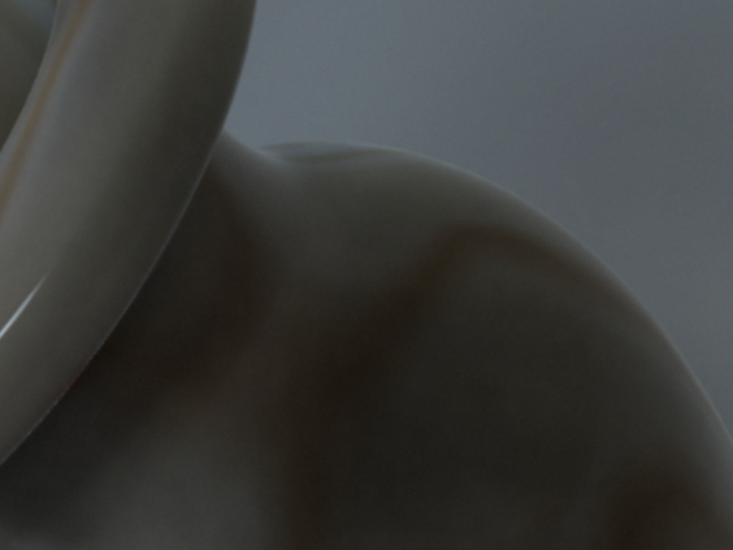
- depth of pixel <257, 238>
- 11.5 cm from the camera.
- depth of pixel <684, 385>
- 14.2 cm from the camera.
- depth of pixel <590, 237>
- 33.2 cm from the camera.
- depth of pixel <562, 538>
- 12.1 cm from the camera.
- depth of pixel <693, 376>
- 14.9 cm from the camera.
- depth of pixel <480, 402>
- 12.1 cm from the camera.
